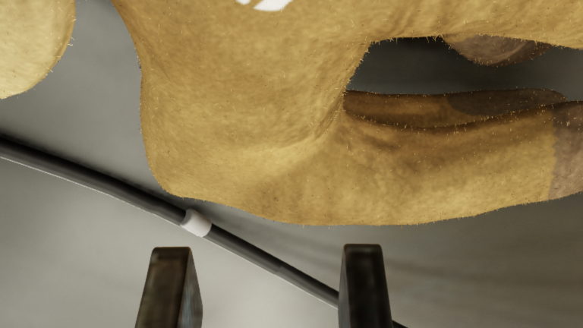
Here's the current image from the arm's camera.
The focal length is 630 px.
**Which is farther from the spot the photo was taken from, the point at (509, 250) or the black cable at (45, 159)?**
the point at (509, 250)

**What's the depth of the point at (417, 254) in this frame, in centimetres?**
28.8cm

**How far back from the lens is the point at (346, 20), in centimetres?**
11.5cm

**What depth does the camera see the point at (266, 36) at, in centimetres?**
11.7cm

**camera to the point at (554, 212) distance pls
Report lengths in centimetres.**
26.5cm

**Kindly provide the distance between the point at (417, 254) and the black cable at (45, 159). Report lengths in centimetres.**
16.3cm

